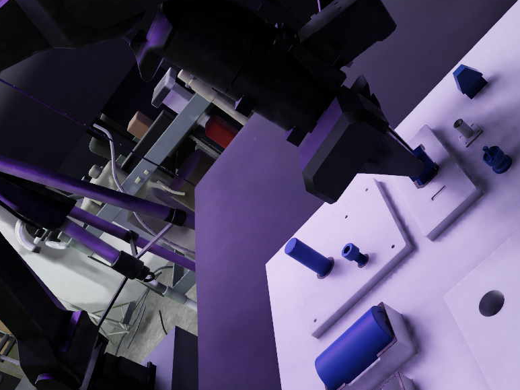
<question>Guess the length of the large blue cylinder at (347, 346).</question>
<answer>5.9 centimetres.</answer>
<question>Estimate the large blue cylinder at (347, 346)'s real width, not how big it looks in the image.</question>
<answer>2.9 centimetres.</answer>
<question>distance camera the large blue cylinder at (347, 346)</question>
<answer>37.9 centimetres.</answer>
